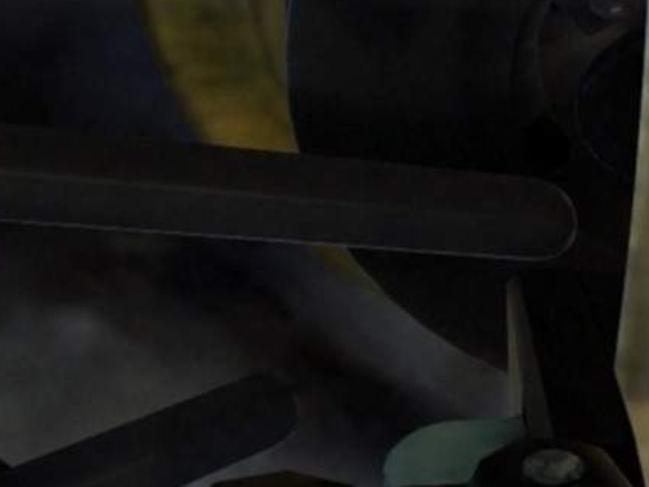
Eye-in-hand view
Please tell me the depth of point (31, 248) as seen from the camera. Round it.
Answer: Approximately 28 cm.
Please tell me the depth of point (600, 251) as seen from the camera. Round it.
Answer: Approximately 22 cm.
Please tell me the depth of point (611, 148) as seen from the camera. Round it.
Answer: Approximately 21 cm.
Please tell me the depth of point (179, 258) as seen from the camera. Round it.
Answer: Approximately 28 cm.
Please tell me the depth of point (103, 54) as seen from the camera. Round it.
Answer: Approximately 25 cm.
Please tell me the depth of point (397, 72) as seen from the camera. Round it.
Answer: Approximately 21 cm.
